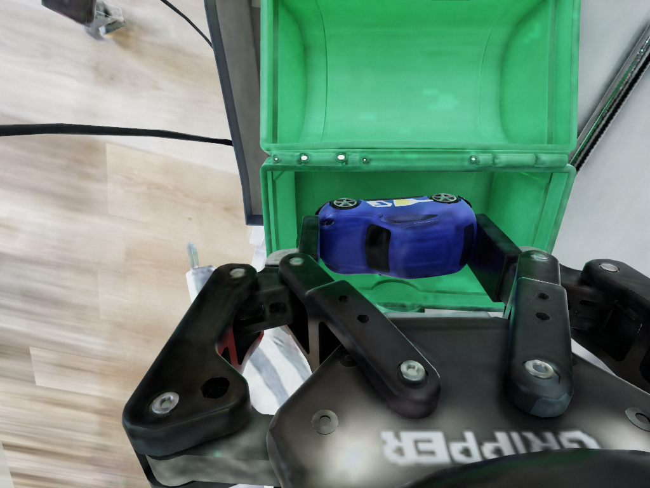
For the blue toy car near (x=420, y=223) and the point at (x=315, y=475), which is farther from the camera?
the blue toy car near (x=420, y=223)
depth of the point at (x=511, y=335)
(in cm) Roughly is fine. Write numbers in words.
eight centimetres
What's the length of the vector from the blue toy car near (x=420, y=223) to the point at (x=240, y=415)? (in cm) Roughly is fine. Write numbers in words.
ten centimetres
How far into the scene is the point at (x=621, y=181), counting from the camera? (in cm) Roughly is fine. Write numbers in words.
twenty-two centimetres
